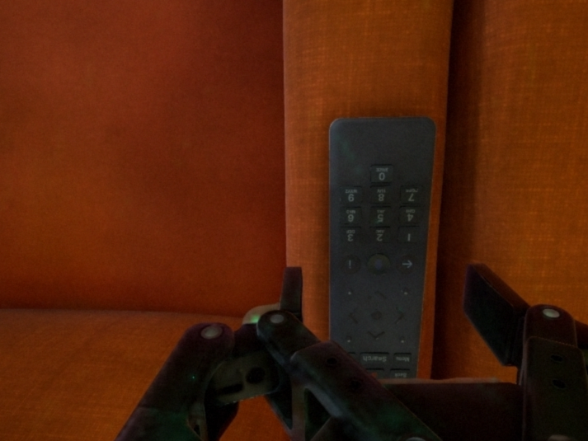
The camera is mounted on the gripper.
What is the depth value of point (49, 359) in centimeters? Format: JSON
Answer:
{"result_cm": 33.2}
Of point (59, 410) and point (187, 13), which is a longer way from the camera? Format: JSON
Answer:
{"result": "point (187, 13)"}
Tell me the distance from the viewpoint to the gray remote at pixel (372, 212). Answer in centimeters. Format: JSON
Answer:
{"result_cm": 18.2}
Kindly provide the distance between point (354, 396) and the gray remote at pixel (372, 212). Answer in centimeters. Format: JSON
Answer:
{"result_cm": 11.0}
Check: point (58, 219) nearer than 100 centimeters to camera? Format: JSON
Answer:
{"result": true}
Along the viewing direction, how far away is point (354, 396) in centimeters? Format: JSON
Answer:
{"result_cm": 8.2}
